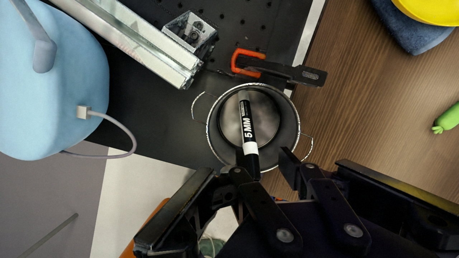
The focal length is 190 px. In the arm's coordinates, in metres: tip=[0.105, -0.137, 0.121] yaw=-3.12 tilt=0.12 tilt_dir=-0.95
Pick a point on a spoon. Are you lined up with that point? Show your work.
Spoon: pixel (448, 123)
Going straight down, the gripper lands at: (256, 146)
Error right in the picture ~ 0.276 m
Error up in the picture ~ 0.001 m
Picture right, in the arm's axes = (cos(yaw), sin(yaw)) = (cos(-3.12), sin(-3.12)) = (-1.000, -0.022)
Picture up, in the arm's axes = (-sin(yaw), cos(yaw)) = (0.022, -1.000)
Move = error right * picture right + error up * picture up = 0.276 * (-1.000, -0.022) + 0.001 * (0.022, -1.000) = (-0.276, -0.007) m
Target = tip + move = (0.105, -0.137) + (-0.276, -0.007) = (-0.171, -0.144) m
Distance to move = sqrt((-0.276)**2 + (-0.007)**2) = 0.276 m
Lined up (within 0.02 m)? 0.276 >= 0.02, so no
